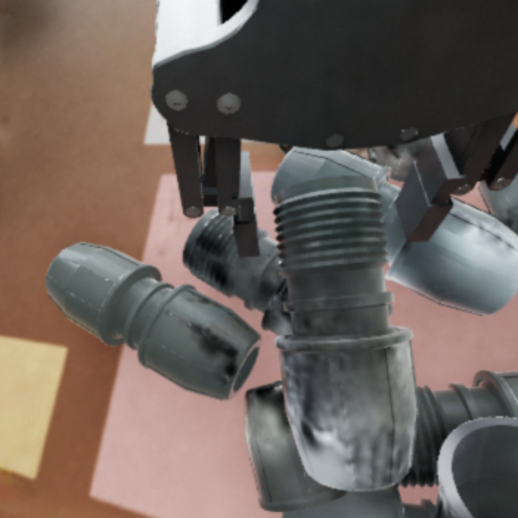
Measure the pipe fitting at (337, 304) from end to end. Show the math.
True size ≈ 9.6 cm
Endpoints: (318, 178), (367, 491)
Size in pixels = √((367 − 318)² + (491 − 178)²) = 317 px
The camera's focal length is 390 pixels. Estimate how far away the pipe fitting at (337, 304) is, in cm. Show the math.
Depth = focal length × true size ÷ size in pixels = 390 × 9.6 ÷ 317 = 11.8 cm
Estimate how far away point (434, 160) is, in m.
0.111
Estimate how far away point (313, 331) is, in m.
0.125
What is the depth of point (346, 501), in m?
0.153
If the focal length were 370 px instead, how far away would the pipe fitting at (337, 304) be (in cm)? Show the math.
Depth = focal length × true size ÷ size in pixels = 370 × 9.6 ÷ 317 = 11.2 cm
